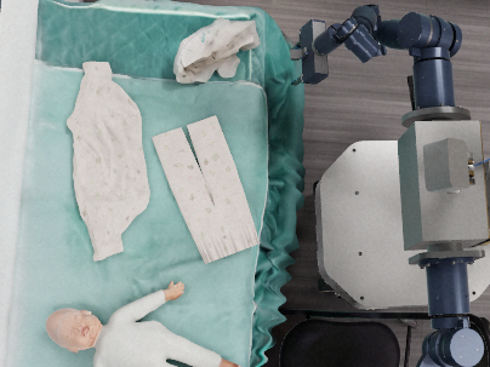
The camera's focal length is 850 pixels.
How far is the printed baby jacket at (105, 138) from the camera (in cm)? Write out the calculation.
Real size ≈ 53.8 cm
Edges: (97, 61), (119, 251)
Size in the image = sqrt((119 - 97)^2 + (251 - 61)^2) = 191 px
Distance from the camera = focal length * real size / size in the image = 850 * 53.8 / 191 = 239.4 cm
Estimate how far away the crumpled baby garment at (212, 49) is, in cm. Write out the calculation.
Real size ≈ 25.6 cm
Edges: (174, 57), (259, 40)
Size in the image = sqrt((259 - 174)^2 + (57 - 40)^2) = 87 px
Distance from the camera = focal length * real size / size in the image = 850 * 25.6 / 87 = 250.1 cm
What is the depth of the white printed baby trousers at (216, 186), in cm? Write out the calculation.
Real size ≈ 18.2 cm
Edges: (177, 201), (238, 178)
Size in the image = sqrt((238 - 177)^2 + (201 - 178)^2) = 65 px
Distance from the camera = focal length * real size / size in the image = 850 * 18.2 / 65 = 238.0 cm
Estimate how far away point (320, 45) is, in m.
2.269
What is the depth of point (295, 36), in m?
3.187
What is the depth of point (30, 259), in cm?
229.8
